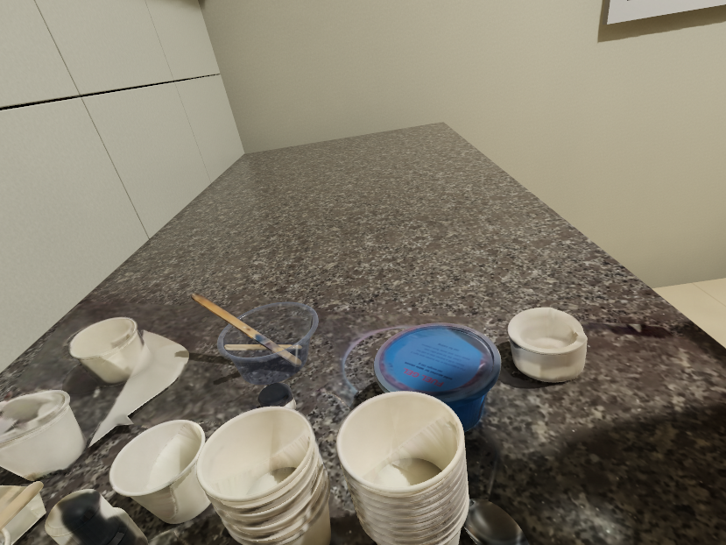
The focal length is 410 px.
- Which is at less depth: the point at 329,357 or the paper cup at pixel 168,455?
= paper cup at pixel 168,455
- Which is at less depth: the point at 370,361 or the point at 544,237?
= point at 370,361
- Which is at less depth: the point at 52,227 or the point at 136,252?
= point at 52,227
